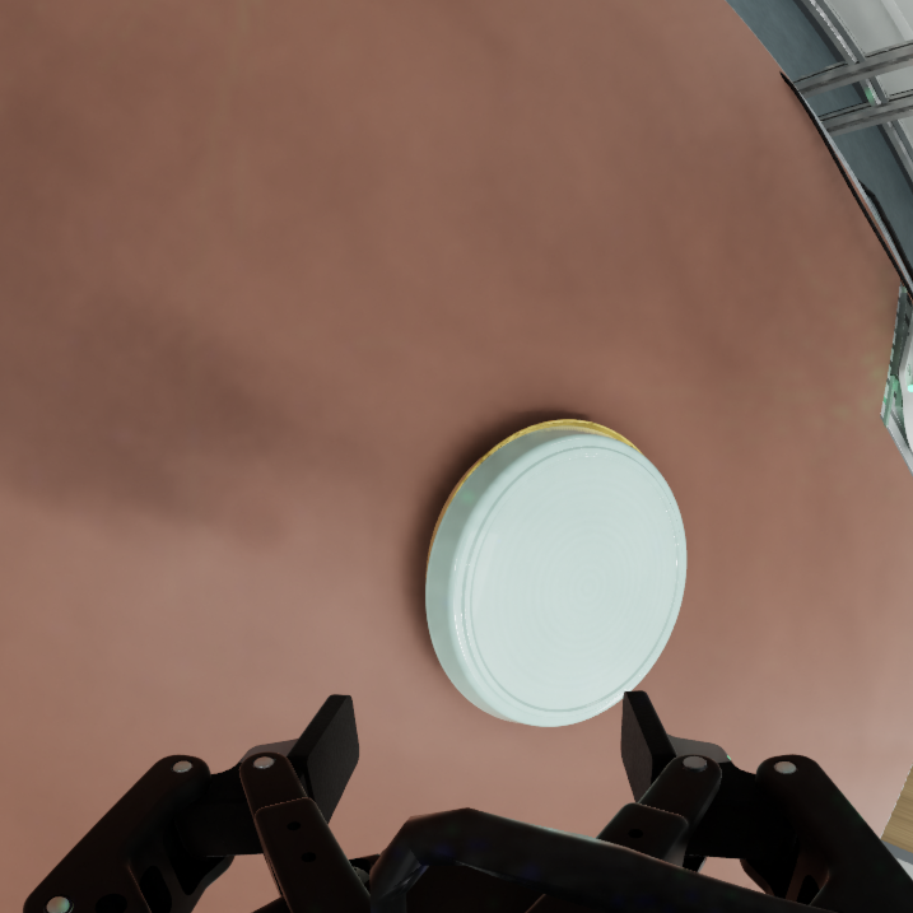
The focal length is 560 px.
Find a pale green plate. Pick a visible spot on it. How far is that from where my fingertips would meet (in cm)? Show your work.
Where the fingertips would meet: at (488, 712), depth: about 15.9 cm
Pale green plate: at (582, 578), depth: about 31.4 cm
Forward = object depth - fingertip depth = 31.4 - 15.9 = 15.5 cm
Right of the fingertips: about 4.0 cm
Down from the fingertips: about -2.4 cm
Straight-line distance = sqrt(forward^2 + right^2 + down^2) = sqrt(15.5^2 + 4.0^2 + (-2.4)^2) = 16.2 cm
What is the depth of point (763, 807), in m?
0.095
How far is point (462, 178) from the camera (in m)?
0.284
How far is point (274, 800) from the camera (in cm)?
8.9
